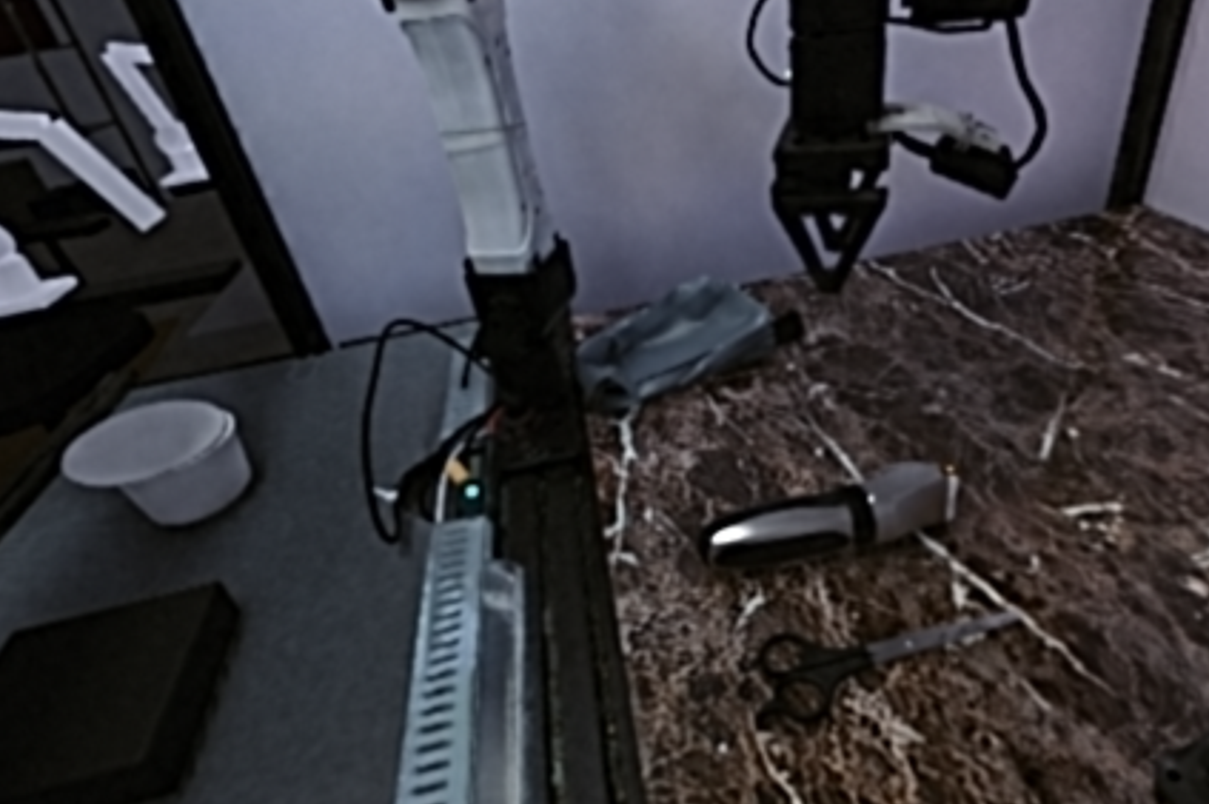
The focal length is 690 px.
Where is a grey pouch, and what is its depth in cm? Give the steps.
Position in the image: (662, 337)
Edges: (578, 379), (760, 305)
Apparent size = sqrt((760 - 578)^2 + (379 - 305)^2) = 196 px
Real size ≈ 19.0 cm
Distance from the camera = focal length * real size / apparent size = 690 * 19.0 / 196 = 66.9 cm
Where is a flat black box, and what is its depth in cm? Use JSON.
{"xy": [112, 708], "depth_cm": 37.9}
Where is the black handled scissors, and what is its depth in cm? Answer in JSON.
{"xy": [845, 665], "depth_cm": 38.0}
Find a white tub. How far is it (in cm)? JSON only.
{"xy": [163, 491], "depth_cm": 53.3}
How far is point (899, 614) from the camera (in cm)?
41.0
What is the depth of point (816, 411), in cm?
58.3
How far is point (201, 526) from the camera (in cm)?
55.7
